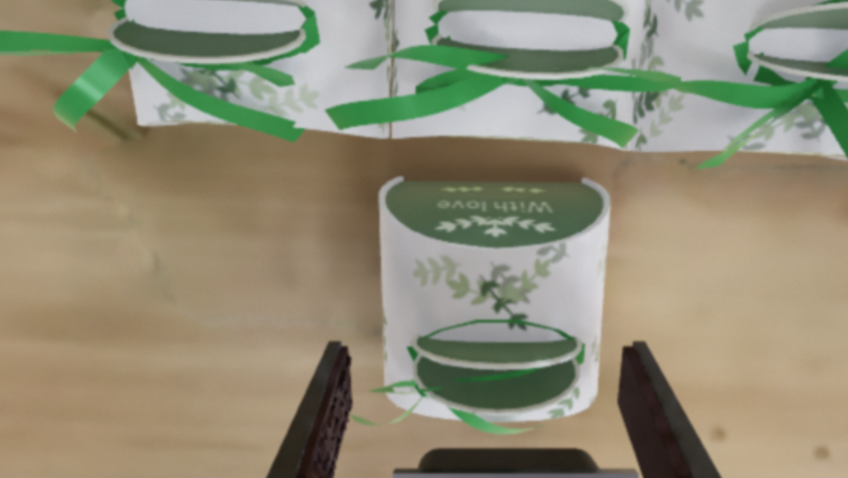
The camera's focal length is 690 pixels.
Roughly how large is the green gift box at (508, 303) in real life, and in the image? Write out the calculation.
Actual size ~ 6.5 cm
Edge pixels: (382, 297), (602, 309)
Size in the image = sqrt((602 - 382)**2 + (309 - 297)**2) = 220 px
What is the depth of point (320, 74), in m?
0.175
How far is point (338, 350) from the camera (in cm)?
18.8
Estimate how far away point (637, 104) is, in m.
0.210
